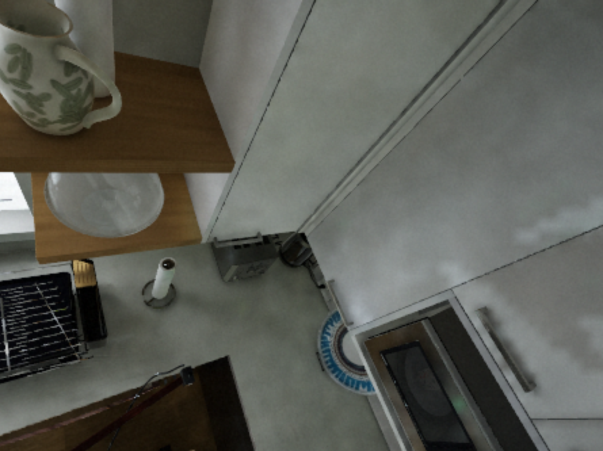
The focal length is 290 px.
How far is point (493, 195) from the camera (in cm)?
60.9
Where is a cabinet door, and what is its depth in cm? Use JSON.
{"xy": [336, 123], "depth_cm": 67.1}
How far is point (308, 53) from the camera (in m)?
0.485
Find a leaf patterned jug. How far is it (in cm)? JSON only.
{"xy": [52, 106], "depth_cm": 44.2}
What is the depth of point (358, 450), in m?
1.340
